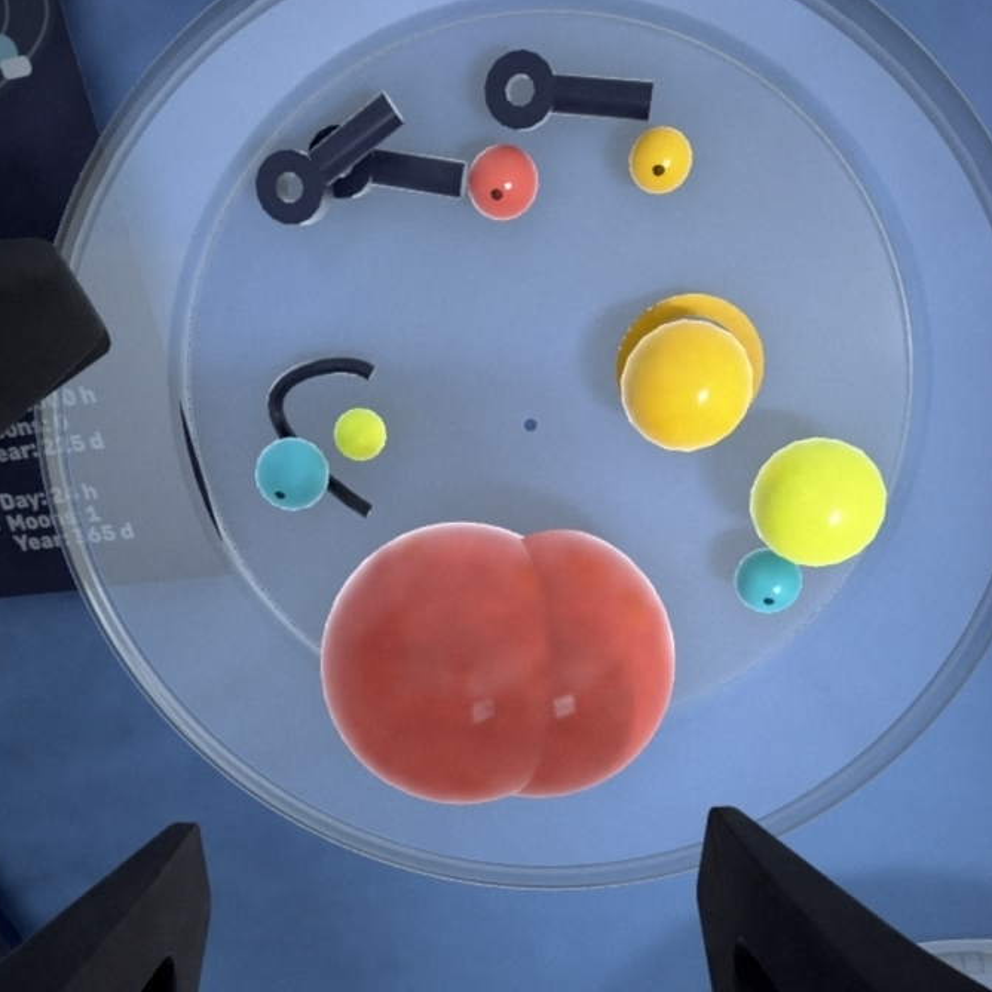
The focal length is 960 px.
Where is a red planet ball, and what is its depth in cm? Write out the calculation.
Position in the image: (578, 679)
Edges: (321, 663), (674, 663)
Size in pixels = 674 - 321 = 353 px
Physical size ≈ 4.9 cm
Depth = focal length × physical size / size in pixels = 960 × 4.9 / 353 = 13.3 cm
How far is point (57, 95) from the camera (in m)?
0.137
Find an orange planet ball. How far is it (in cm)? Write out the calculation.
Position in the image: (694, 398)
Edges: (657, 443), (716, 326)
Size in pixels = √((716 - 657)² + (443 - 326)²) = 131 px
Physical size ≈ 1.7 cm
Depth = focal length × physical size / size in pixels = 960 × 1.7 / 131 = 12.5 cm
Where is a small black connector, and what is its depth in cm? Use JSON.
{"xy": [444, 177], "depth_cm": 13.0}
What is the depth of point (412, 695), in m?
0.123
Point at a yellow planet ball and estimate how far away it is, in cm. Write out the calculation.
Position in the image: (836, 508)
Edges: (770, 549), (865, 454)
Size in pixels = √((865 - 770)² + (549 - 454)²) = 134 px
Physical size ≈ 1.8 cm
Depth = focal length × physical size / size in pixels = 960 × 1.8 / 134 = 12.9 cm
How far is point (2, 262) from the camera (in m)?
0.093
